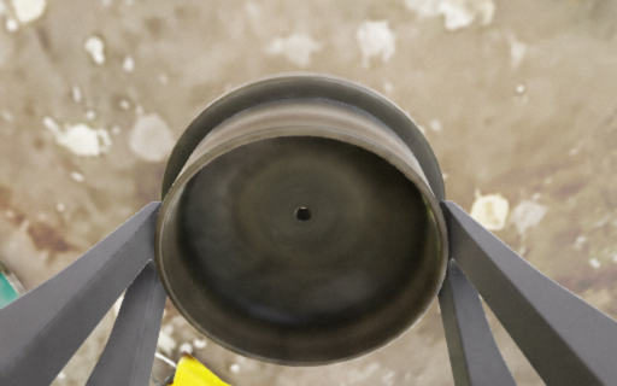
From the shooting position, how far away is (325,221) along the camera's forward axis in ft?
0.38

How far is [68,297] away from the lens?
63 mm

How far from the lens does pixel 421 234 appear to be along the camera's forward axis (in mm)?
108

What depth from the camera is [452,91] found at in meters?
0.17

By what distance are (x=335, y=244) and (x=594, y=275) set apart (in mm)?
172

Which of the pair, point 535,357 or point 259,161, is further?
point 259,161

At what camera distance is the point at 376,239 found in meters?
0.12

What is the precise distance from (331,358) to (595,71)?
0.565 feet

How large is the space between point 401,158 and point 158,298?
0.07 meters

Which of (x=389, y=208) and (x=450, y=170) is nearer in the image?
(x=389, y=208)

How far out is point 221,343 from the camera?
0.345 ft

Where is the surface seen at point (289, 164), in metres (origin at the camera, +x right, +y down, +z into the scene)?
(-0.005, -0.008, 0.108)

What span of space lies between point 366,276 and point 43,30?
167mm

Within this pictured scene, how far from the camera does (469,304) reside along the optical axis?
0.09 m

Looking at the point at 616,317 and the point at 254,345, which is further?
the point at 616,317

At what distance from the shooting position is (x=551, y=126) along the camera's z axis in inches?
7.12

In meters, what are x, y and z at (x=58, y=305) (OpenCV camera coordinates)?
(-0.040, 0.018, 0.061)
